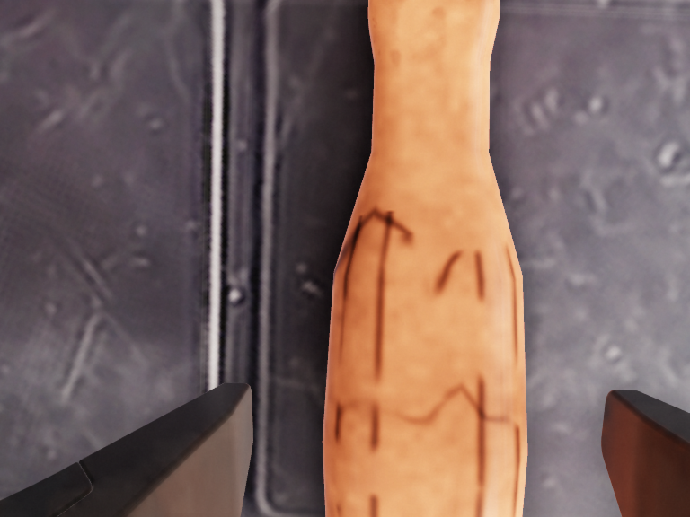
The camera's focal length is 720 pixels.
Point <436, 284> — depth? -> It's about 99 mm away.
Where along the depth axis is point <494, 483>, counting from the camera? -> 101 mm or so.
What distance is there between point <436, 284> and point <656, 417>? -> That's roughly 33 mm.
